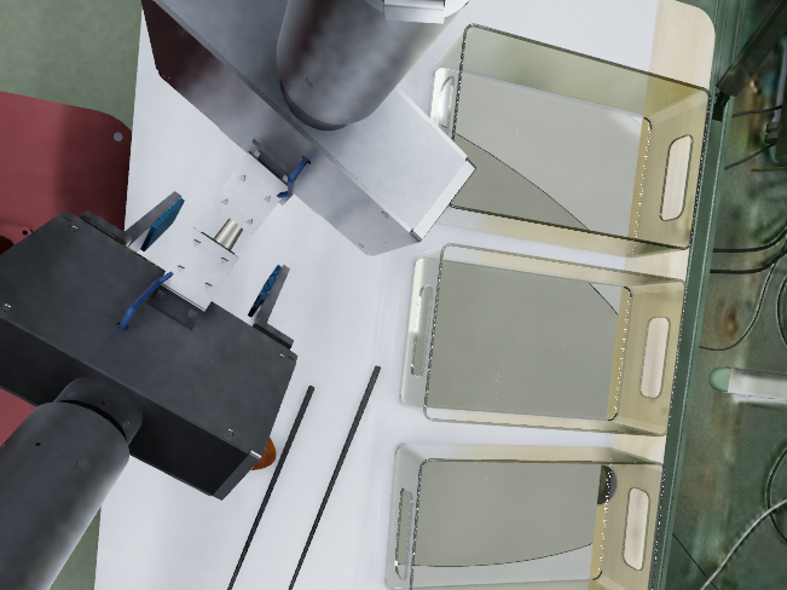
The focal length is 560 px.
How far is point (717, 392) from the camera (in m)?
1.425
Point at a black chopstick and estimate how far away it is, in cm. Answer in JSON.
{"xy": [300, 418], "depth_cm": 52.6}
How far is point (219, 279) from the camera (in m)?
0.297
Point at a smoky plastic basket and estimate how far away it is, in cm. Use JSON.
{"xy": [557, 341], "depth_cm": 59.3}
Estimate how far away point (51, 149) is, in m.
0.746
